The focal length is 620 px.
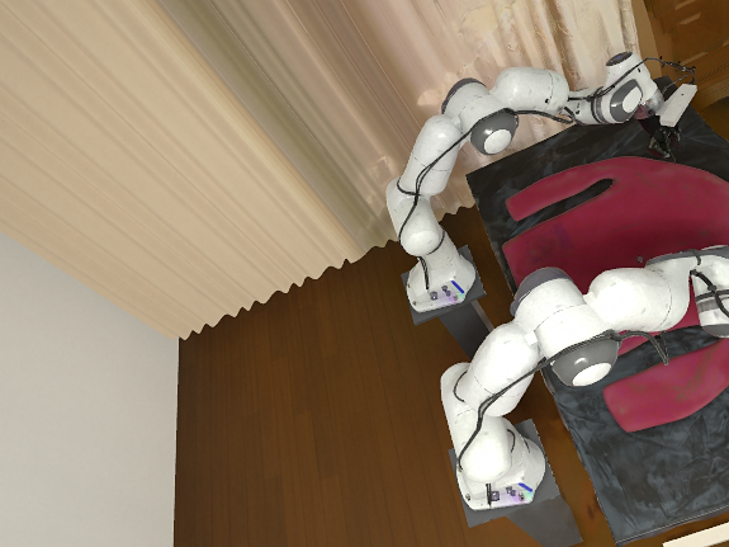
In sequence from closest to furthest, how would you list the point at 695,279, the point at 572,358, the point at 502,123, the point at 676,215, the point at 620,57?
the point at 572,358, the point at 695,279, the point at 502,123, the point at 620,57, the point at 676,215

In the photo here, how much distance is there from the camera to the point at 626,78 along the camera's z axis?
152.3 centimetres

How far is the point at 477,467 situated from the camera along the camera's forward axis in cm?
116.5

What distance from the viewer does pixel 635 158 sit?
1819 millimetres

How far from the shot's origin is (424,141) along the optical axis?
144.9cm

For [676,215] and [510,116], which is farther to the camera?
[676,215]

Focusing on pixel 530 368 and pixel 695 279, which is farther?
pixel 695 279

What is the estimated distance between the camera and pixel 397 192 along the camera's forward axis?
5.292 ft

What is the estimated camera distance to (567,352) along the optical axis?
3.167 ft

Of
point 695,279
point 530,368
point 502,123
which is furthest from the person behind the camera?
point 502,123

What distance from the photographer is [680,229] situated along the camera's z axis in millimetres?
1633

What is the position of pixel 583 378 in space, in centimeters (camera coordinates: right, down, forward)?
(35.3, 16.9, 97.2)

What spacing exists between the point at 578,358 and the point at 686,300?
0.248 metres

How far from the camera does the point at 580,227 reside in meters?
1.781

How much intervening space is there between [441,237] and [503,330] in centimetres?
64.8

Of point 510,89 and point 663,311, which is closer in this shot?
point 663,311

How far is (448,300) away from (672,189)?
71.3cm

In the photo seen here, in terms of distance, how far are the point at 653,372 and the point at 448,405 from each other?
0.576m

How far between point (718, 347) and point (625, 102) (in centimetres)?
64.1

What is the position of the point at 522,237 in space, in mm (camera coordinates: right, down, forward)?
(483, -108, 1853)

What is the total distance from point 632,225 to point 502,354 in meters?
0.902

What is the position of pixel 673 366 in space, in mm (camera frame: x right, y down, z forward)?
(751, 225, 1456)

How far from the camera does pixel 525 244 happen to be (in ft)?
6.026
